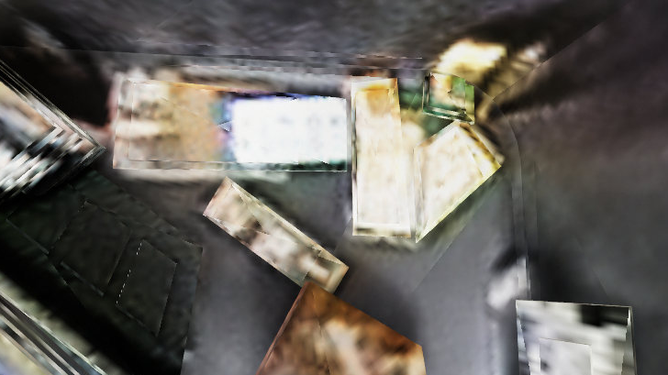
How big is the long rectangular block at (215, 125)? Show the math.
Physical size ~ 6.8 cm
Edges: (116, 122), (346, 130)
Size in pixels = sqrt((346 - 116)**2 + (130 - 122)**2) = 230 px
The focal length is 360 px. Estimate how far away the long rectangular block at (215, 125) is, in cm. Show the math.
Distance = focal length * physical size / size in pixels = 360 * 6.8 / 230 = 10.6 cm
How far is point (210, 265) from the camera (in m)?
0.106
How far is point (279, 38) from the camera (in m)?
0.101
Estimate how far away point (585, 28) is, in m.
0.082
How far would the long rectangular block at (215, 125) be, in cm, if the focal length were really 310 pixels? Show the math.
Distance = focal length * physical size / size in pixels = 310 * 6.8 / 230 = 9.2 cm
